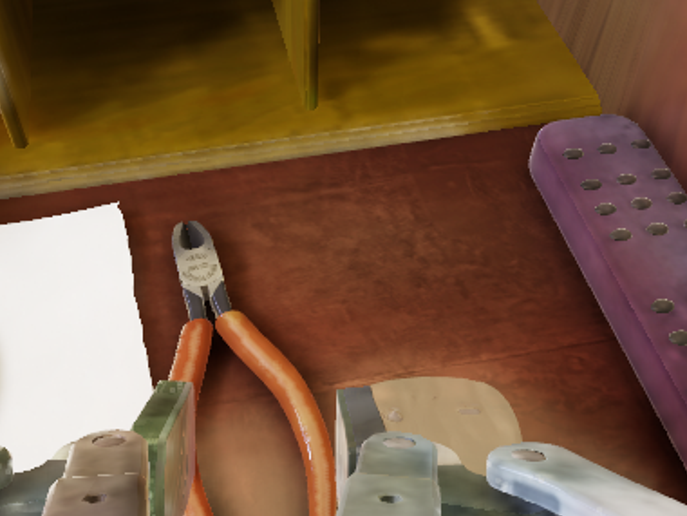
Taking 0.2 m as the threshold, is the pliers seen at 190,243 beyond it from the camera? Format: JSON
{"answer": true}

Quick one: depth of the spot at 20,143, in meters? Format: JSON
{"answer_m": 0.312}

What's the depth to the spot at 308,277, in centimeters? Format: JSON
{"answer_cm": 28.8}

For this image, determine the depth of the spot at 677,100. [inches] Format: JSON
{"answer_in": 11.7}

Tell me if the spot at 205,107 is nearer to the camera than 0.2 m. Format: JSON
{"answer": false}

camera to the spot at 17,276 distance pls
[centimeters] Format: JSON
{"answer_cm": 27.8}

